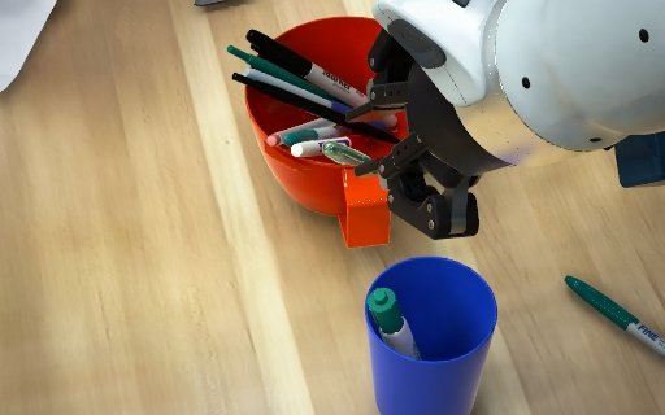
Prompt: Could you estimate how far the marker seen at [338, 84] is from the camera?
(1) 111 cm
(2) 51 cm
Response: 1

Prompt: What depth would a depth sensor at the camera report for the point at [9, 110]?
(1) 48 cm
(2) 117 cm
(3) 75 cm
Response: 2

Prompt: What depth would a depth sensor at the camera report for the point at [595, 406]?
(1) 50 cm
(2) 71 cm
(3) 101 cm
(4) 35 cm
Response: 3

